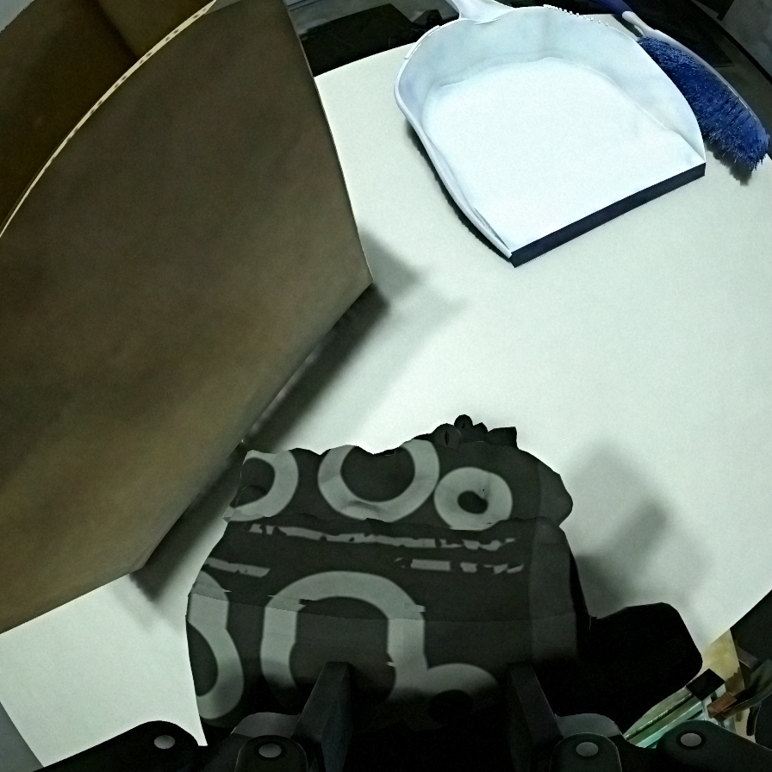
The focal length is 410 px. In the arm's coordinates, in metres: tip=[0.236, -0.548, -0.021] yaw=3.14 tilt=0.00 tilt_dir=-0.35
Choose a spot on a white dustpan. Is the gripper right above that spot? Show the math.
White dustpan: pixel (494, 90)
Where the gripper would land: (428, 669)
Offset right in the image ≈ 0.057 m
Offset up in the image ≈ 0.360 m
Image right, in the arm's axes = (cos(yaw), sin(yaw)) = (cos(3.14), sin(3.14)) = (-1.000, 0.002)
Image up, in the arm's axes = (-sin(yaw), cos(yaw)) = (-0.002, -1.000)
Move = offset right × image right + offset up × image up = 0.057 × (-1.000, 0.002) + 0.360 × (-0.002, -1.000) = (-0.058, -0.360) m
Target = tip + move = (0.236, -0.548) + (-0.058, -0.360) = (0.178, -0.908) m
Length of the move = √((-0.058)² + (-0.360)²) = 0.365 m
Lined up (within 0.02 m)? 0.365 ≥ 0.02, so no
